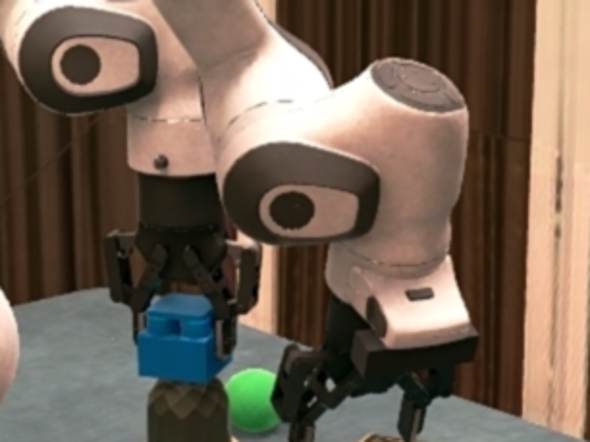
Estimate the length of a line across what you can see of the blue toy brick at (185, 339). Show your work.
Physical span ≈ 7.7 cm
Opposite edges: (182, 380), (189, 295)
Apparent span = √((189 - 182)² + (380 - 295)²) = 85 px
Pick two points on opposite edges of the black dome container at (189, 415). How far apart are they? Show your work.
Physical span ≈ 7.4 cm
Opposite edges: (146, 421), (231, 418)
Apparent span = √((231 - 146)² + (421 - 418)²) = 85 px
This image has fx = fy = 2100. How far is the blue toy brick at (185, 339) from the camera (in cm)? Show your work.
Distance from the camera = focal length × physical span / apparent span = 2100 × 7.7 / 85 = 190.2 cm
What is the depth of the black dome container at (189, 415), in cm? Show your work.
Distance from the camera = focal length × physical span / apparent span = 2100 × 7.4 / 85 = 182.8 cm
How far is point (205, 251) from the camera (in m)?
1.780
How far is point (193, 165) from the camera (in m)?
1.730
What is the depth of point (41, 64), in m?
1.670
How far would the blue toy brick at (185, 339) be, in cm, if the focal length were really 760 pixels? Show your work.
Distance from the camera = focal length × physical span / apparent span = 760 × 7.7 / 85 = 68.8 cm
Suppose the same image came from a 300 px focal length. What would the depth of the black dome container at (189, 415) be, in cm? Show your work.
Distance from the camera = focal length × physical span / apparent span = 300 × 7.4 / 85 = 26.1 cm
